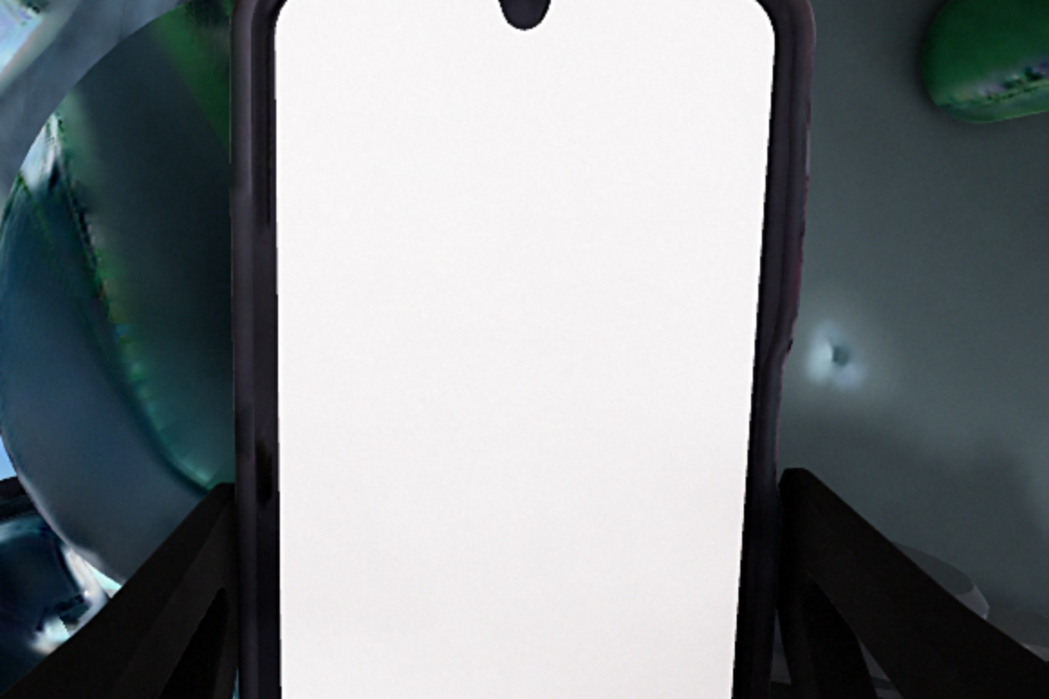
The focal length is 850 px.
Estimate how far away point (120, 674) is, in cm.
8.6
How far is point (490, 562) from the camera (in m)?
0.124
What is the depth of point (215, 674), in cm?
11.6
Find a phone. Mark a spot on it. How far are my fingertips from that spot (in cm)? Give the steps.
Where the fingertips would meet: pixel (508, 500), depth ≈ 12.9 cm
Phone: pixel (517, 260), depth ≈ 11.8 cm
Ahead = object depth - fingertip depth = 11.8 - 12.9 = -1.1 cm
Right of the fingertips ≈ 0.1 cm
Down from the fingertips ≈ -3.5 cm
Total distance = sqrt(ahead^2 + right^2 + down^2) = sqrt((-1.1)^2 + 0.1^2 + (-3.5)^2) = 3.7 cm
